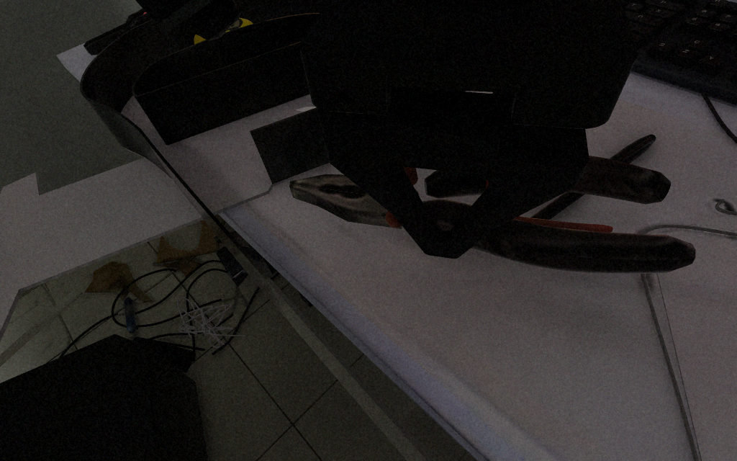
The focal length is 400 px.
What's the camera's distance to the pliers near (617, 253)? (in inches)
The range from the camera to the pliers near (617, 253) is 5.7 inches.
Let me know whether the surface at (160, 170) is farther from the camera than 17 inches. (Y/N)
N
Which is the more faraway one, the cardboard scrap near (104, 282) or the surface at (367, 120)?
Of the pair the cardboard scrap near (104, 282) and the surface at (367, 120), the one farther out is the cardboard scrap near (104, 282).
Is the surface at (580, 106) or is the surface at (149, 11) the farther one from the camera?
Between the surface at (149, 11) and the surface at (580, 106), the one that lies farther from the camera is the surface at (149, 11).
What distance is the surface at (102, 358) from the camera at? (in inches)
The camera sees the surface at (102, 358) at a depth of 30.5 inches.
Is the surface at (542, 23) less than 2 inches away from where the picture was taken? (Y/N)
N
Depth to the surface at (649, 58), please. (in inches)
From where the picture was taken, the surface at (649, 58) is about 13.1 inches away.
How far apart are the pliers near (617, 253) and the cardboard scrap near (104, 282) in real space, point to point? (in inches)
Going straight from the pliers near (617, 253) to the cardboard scrap near (104, 282) covers 54.7 inches.
